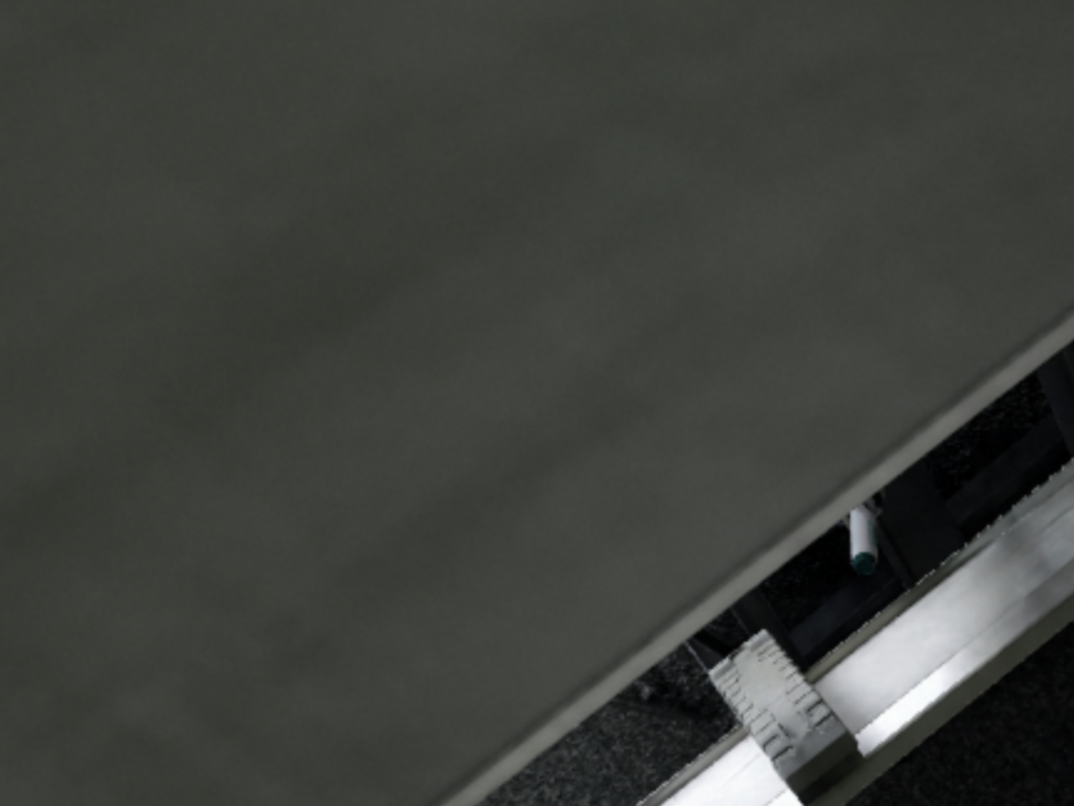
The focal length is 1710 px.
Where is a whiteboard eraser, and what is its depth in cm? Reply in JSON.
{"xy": [766, 680], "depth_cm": 120.9}
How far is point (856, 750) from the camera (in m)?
1.172
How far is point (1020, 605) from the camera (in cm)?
121.9
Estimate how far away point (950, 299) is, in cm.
104.8
